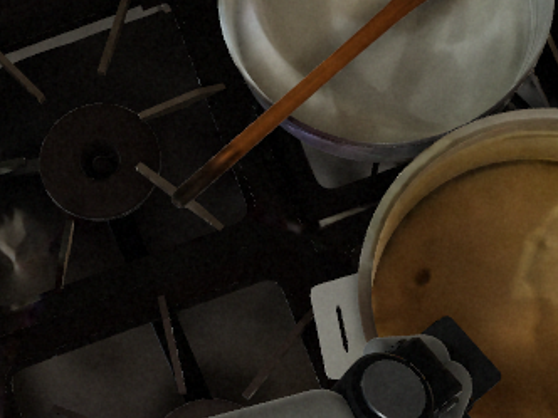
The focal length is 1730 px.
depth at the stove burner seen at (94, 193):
1.65 meters
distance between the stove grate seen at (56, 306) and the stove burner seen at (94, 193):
0.13 meters
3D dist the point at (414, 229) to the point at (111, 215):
0.30 meters
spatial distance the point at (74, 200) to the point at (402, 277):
0.34 meters
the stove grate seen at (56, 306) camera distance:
1.58 meters
